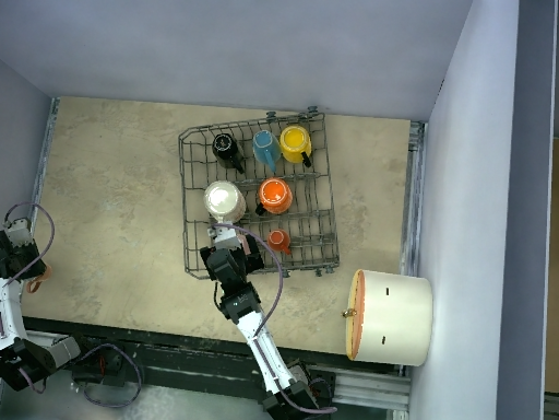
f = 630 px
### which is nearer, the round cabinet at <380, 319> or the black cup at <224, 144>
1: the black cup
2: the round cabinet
2

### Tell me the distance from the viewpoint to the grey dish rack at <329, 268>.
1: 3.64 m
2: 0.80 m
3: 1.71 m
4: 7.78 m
3

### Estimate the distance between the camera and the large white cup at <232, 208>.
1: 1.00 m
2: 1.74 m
2

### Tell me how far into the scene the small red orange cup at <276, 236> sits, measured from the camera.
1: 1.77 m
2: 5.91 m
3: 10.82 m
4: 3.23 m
1

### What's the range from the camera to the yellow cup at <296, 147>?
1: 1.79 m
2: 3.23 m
1

